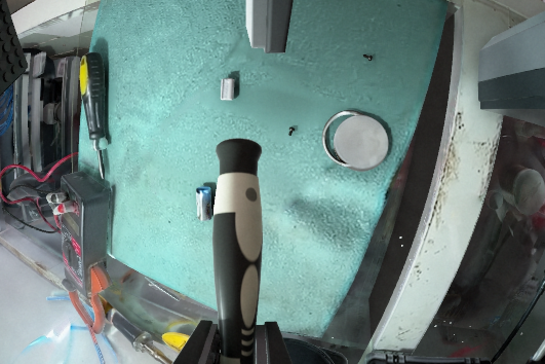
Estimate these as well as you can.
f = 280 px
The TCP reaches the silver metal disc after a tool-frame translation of 3.1 inches right, 3.5 inches up and 3.6 inches forward.
